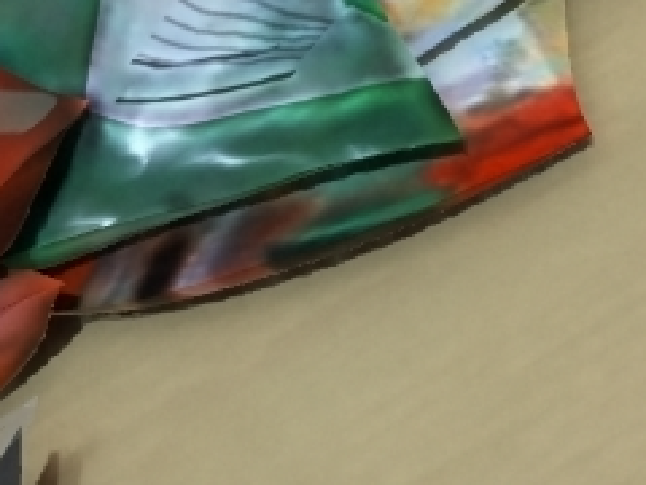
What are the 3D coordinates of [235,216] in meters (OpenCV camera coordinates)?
(-0.023, -0.007, 0.428)

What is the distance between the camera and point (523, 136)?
428mm

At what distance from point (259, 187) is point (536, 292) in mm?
78

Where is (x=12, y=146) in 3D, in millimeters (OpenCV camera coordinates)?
(-79, -24, 411)

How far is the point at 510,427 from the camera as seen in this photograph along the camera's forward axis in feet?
1.23

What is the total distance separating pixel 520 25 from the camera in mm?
460

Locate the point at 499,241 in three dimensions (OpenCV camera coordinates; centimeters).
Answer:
(4.6, 0.0, 41.5)

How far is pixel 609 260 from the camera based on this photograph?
401mm

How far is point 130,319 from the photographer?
433 millimetres

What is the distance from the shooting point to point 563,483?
36.0cm

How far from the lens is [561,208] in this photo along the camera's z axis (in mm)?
417

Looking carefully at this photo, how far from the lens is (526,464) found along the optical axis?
1.203ft

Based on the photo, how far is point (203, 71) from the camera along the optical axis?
42.9cm
